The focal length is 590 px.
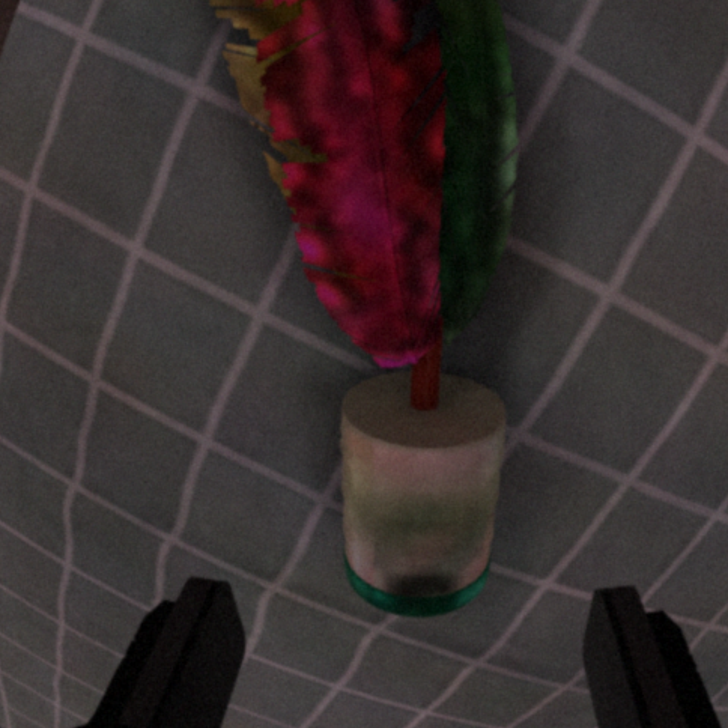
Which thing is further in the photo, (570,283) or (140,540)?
(140,540)

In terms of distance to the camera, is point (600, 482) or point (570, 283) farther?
point (600, 482)

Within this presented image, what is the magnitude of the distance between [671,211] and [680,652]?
10.3cm

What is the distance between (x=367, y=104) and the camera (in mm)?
96

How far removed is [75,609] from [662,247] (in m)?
0.259

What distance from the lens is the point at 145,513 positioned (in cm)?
19.0

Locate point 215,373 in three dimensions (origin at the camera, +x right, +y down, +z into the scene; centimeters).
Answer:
(-4.2, 0.3, 16.4)

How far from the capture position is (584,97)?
0.121m

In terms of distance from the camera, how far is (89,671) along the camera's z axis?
245 millimetres

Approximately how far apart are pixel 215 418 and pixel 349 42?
0.114 meters

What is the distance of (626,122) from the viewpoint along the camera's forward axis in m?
0.122

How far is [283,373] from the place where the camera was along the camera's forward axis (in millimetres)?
161

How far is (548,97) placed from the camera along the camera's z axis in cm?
12.2

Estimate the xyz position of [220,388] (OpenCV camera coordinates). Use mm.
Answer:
(-41, 8, 166)

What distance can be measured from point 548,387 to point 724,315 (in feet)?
0.173

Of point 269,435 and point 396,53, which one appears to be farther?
point 269,435

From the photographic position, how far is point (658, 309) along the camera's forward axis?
14.0 centimetres

